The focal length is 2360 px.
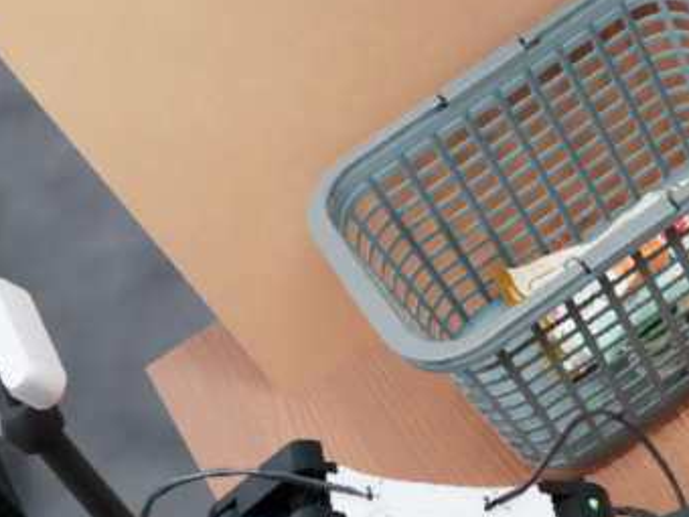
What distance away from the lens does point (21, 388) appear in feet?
3.938

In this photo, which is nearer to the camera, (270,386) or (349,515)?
(349,515)

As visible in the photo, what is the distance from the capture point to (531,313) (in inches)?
77.73

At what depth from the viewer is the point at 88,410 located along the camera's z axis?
3.616 m

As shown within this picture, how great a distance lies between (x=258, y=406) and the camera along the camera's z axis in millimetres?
2419

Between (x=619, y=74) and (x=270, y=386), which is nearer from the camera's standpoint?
(x=619, y=74)

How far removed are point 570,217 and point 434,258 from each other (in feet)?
0.475

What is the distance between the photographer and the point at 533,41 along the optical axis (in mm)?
2180

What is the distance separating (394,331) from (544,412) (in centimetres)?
17.1

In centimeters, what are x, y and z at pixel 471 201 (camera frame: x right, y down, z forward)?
(12.1, -5.4, 224.3)

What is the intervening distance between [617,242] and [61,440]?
77.8 centimetres

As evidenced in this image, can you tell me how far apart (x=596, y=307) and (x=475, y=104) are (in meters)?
0.224

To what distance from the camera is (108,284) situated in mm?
3778

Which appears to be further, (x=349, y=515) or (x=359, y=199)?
(x=359, y=199)

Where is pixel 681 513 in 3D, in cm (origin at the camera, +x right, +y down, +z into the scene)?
(26.0, 19.7, 181.1)

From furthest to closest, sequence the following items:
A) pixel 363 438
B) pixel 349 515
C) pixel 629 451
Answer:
pixel 363 438
pixel 629 451
pixel 349 515

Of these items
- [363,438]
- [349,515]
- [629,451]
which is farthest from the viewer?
[363,438]

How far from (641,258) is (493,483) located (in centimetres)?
32.1

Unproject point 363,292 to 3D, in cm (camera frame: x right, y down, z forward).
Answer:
(1.7, 3.0, 205.8)

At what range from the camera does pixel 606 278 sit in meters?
2.012

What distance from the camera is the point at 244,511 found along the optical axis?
1.742m

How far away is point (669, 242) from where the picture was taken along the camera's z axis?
2019 millimetres

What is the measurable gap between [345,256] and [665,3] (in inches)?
15.44
